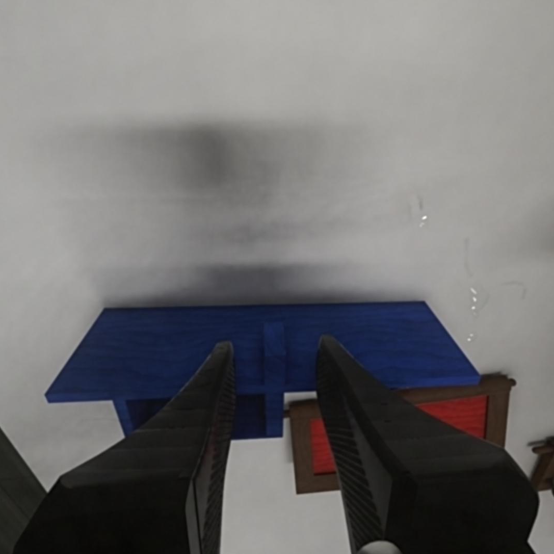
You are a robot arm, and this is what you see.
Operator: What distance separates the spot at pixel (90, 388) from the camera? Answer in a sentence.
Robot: The depth of the spot at pixel (90, 388) is 0.131 metres.
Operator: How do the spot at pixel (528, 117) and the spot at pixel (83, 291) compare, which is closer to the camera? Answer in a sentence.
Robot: In the depth comparison of the spot at pixel (528, 117) and the spot at pixel (83, 291), the closer one is the spot at pixel (528, 117).
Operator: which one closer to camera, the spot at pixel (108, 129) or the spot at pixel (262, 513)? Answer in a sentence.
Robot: Of the spot at pixel (108, 129) and the spot at pixel (262, 513), the one in front from the camera's view is the spot at pixel (108, 129).
